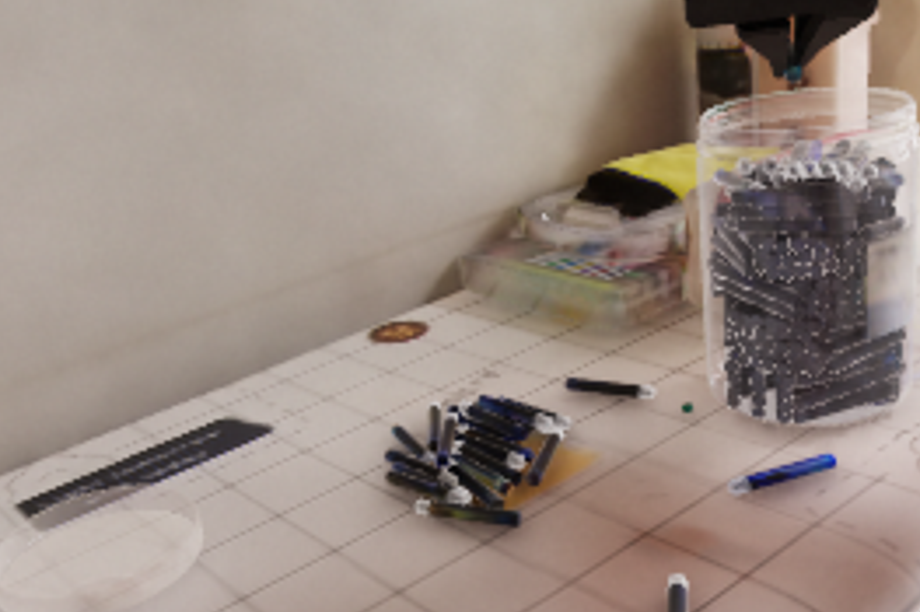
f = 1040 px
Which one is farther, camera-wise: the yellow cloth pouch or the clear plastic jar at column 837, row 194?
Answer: yellow cloth pouch
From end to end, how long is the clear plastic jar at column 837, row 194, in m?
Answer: 0.175
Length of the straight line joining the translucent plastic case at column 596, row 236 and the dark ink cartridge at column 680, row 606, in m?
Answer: 0.370
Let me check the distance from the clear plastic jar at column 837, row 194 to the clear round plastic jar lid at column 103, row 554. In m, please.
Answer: 0.377
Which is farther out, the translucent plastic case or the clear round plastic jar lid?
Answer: translucent plastic case
